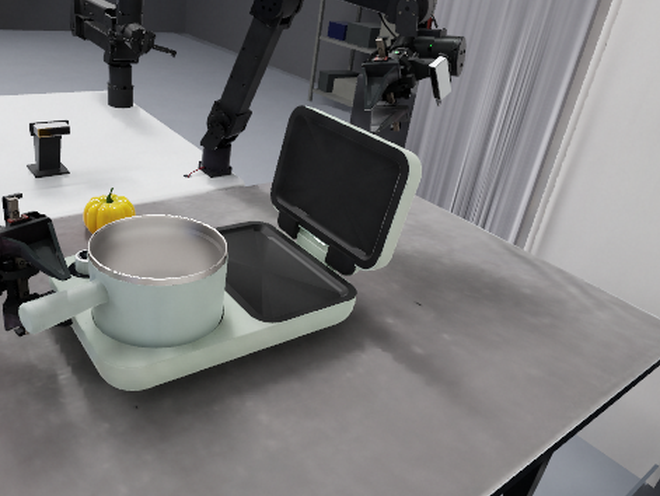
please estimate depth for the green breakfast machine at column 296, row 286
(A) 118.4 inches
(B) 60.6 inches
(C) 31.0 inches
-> (C)
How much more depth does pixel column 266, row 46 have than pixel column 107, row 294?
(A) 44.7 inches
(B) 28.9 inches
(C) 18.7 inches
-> (C)
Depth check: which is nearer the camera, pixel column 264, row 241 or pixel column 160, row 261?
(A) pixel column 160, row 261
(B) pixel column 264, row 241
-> (A)
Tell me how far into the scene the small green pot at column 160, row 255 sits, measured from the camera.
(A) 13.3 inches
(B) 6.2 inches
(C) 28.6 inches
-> (C)
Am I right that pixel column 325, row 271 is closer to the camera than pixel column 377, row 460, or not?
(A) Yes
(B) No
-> (B)
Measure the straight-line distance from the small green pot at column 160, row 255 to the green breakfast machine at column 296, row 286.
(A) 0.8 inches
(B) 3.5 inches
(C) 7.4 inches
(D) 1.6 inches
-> (C)
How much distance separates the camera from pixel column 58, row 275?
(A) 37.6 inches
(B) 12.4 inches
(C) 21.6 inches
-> (C)
